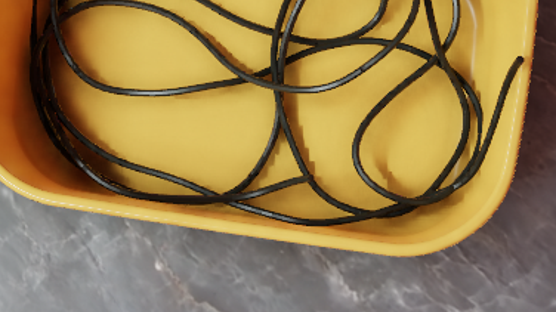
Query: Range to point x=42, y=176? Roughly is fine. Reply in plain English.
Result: I'd estimate 59 cm.
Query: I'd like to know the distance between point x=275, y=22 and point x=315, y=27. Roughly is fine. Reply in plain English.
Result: ~2 cm
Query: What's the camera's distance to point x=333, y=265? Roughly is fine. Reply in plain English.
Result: 60 cm or so.
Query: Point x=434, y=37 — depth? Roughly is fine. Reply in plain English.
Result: It's about 59 cm away.
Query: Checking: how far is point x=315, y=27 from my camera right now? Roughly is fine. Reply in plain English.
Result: The camera is 61 cm from point x=315, y=27.
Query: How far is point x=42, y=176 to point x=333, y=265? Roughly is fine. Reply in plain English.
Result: Around 14 cm, point to point.
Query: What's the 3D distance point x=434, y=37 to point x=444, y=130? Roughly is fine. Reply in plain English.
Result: Roughly 5 cm.
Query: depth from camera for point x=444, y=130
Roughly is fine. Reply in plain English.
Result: It's roughly 60 cm from the lens.
